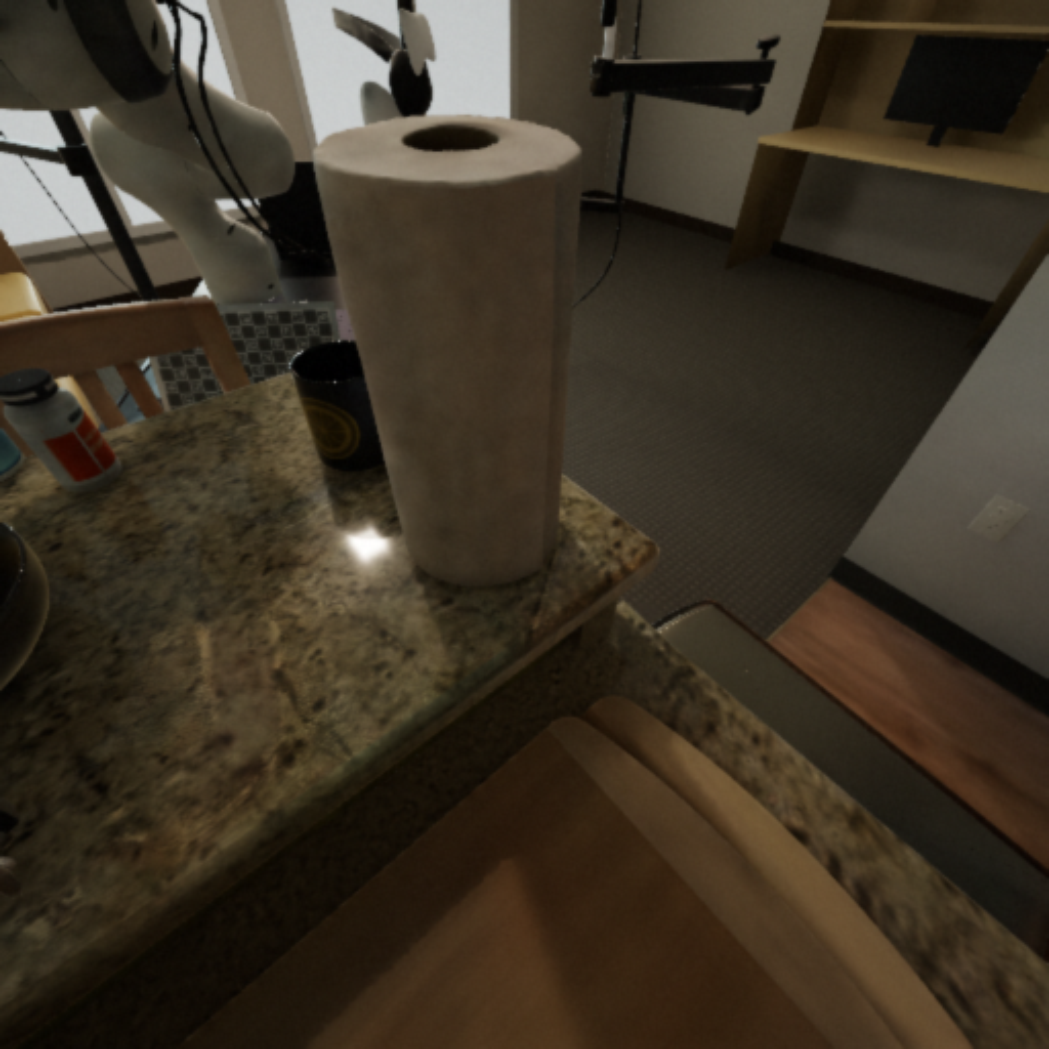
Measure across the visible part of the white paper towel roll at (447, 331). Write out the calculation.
Physical size ≈ 29.4 cm
Opposite edges: (447, 114), (447, 581)
Size in pixels = 581 − 114 = 467 px
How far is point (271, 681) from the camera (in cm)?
35.9
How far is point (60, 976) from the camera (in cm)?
25.1
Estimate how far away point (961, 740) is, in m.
1.31
